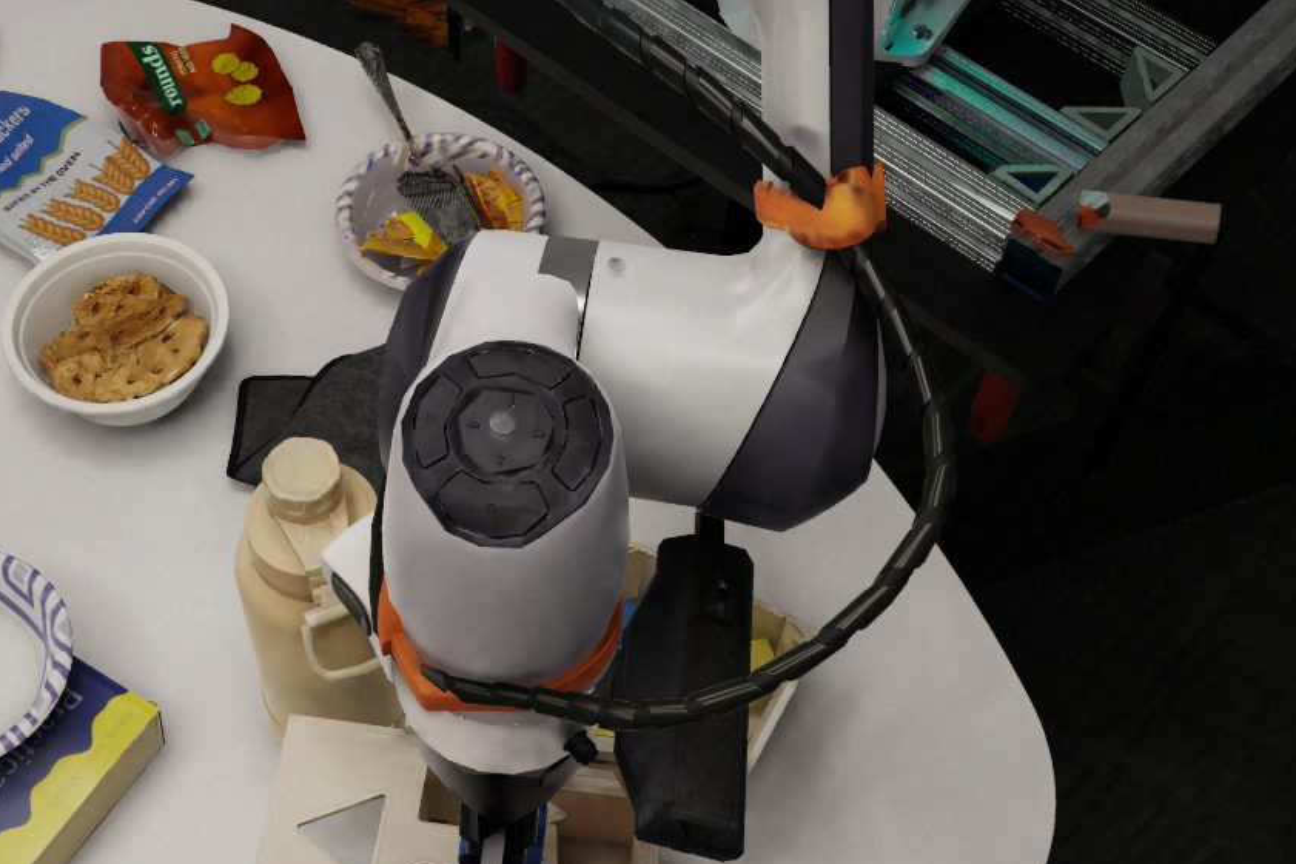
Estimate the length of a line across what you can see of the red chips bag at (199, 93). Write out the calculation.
Physical size ≈ 14.0 cm
Endpoints: (114, 106), (287, 80)
Size in the image = √((287 - 114)² + (106 - 80)²) = 175 px
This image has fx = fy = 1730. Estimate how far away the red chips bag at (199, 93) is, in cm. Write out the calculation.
Distance = focal length · physical size / size in the image = 1730 · 14.0 / 175 = 138.4 cm
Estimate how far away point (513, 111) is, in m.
2.368
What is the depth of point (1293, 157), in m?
2.268
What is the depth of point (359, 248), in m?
1.219
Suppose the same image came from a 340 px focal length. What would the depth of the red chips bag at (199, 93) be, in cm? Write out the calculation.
Distance = focal length · physical size / size in the image = 340 · 14.0 / 175 = 27.2 cm
